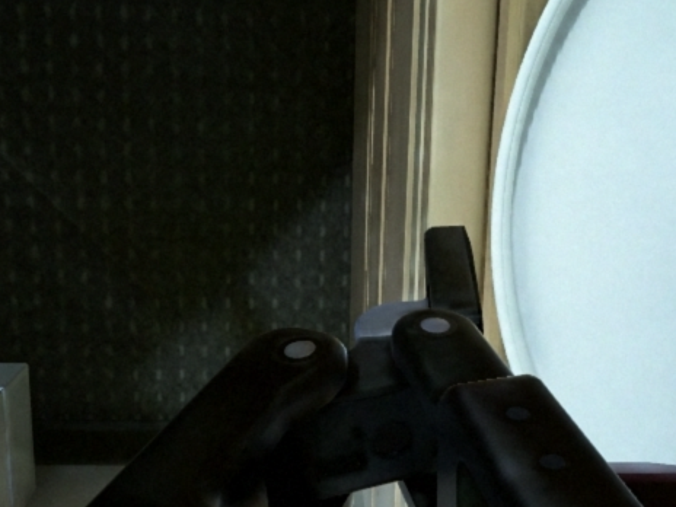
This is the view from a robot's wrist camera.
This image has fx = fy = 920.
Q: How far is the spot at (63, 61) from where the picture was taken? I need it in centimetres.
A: Somewhere near 95.8 centimetres.
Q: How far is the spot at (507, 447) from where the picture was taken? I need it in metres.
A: About 0.091 metres from the camera.
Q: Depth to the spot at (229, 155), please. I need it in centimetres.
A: Approximately 97.9 centimetres.
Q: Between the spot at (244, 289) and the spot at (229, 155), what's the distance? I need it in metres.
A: Estimated: 0.144 metres.
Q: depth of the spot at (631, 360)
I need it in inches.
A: I'd estimate 10.7 inches.
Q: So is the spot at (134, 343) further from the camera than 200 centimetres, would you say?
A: no
